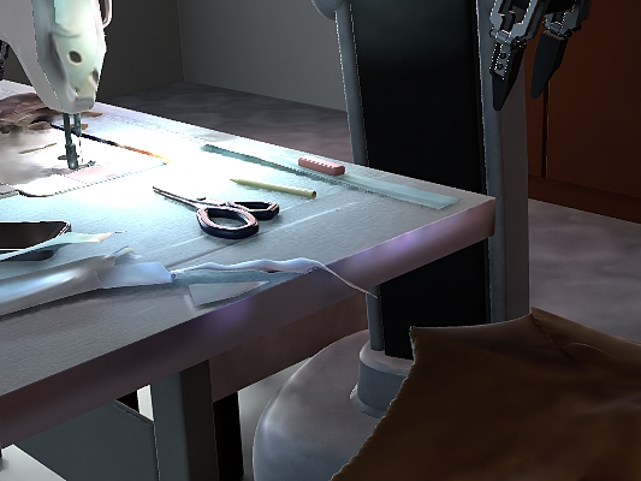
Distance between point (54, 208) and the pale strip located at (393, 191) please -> 34 cm
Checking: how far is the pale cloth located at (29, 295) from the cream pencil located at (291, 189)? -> 32 cm
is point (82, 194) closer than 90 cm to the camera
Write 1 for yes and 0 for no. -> 0
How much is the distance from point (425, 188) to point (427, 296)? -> 43 cm
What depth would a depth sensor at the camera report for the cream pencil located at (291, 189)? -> 109 cm
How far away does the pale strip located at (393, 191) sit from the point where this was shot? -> 108 cm
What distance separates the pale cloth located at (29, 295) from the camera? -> 86 cm
